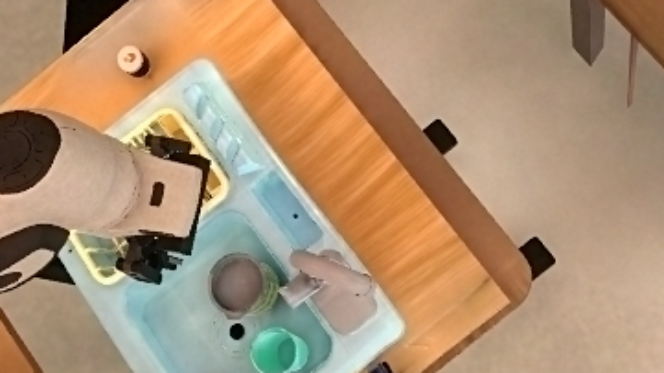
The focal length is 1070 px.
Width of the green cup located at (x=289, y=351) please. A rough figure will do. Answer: 2 inches
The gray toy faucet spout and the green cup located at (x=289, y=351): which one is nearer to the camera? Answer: The gray toy faucet spout
